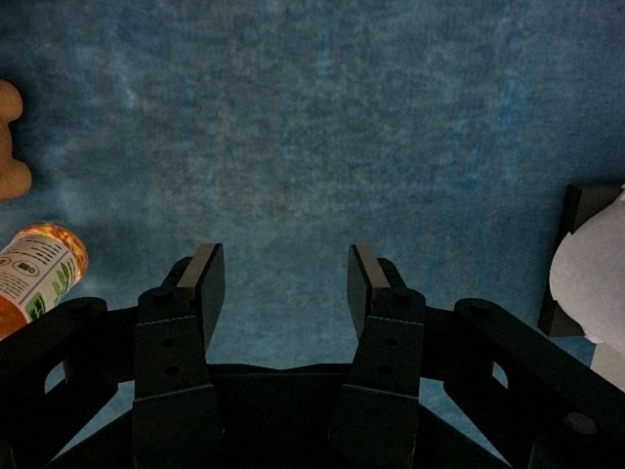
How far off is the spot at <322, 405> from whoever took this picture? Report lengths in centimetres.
Roughly 8.0 cm.
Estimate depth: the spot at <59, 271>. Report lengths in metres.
Its depth is about 0.372 m.
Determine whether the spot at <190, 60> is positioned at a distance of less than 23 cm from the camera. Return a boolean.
false
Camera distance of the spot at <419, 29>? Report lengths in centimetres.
Depth: 40.5 cm.
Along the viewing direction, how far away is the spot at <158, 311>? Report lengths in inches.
I'd estimate 4.3 in.
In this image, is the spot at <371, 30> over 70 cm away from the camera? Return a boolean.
false
